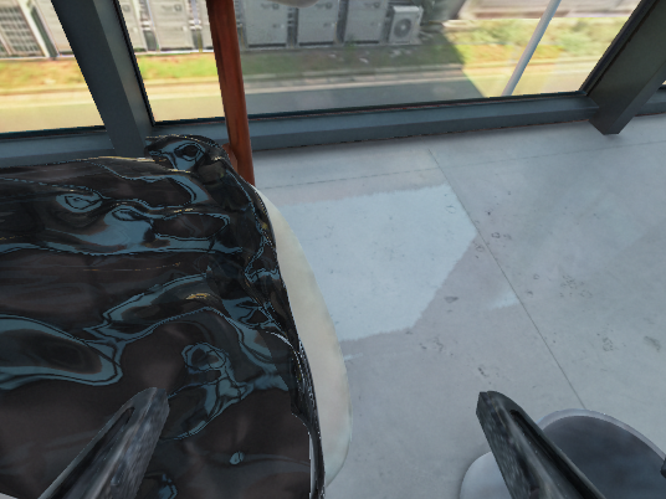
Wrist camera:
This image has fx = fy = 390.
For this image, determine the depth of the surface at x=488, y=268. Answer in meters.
Maybe 0.944 meters.
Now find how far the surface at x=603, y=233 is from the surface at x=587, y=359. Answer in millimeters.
~395 millimeters
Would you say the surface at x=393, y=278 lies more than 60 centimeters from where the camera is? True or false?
true
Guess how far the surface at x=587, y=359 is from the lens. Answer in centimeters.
That's 84.1 centimeters.
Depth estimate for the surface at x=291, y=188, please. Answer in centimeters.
About 101.6 centimeters.
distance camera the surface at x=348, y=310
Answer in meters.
It's 0.836 meters away.
